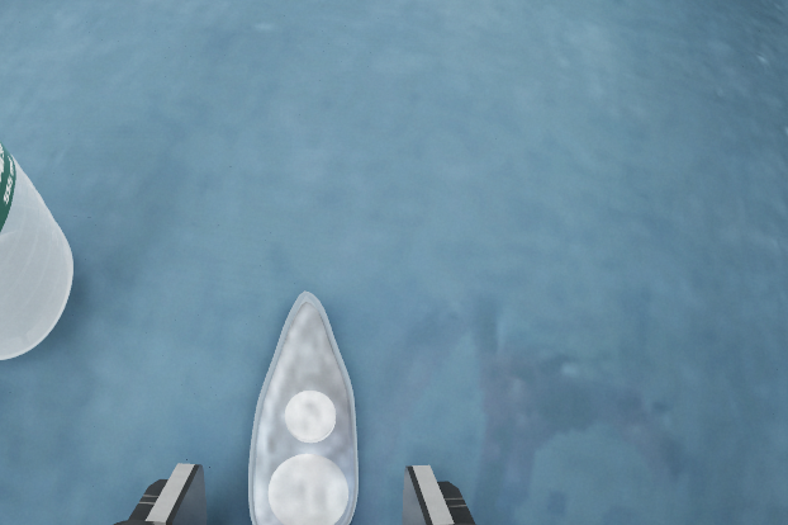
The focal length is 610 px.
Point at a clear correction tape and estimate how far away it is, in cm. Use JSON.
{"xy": [304, 500], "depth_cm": 18.1}
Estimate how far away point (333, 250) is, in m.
0.231
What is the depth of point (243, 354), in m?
0.215
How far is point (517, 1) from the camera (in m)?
0.290
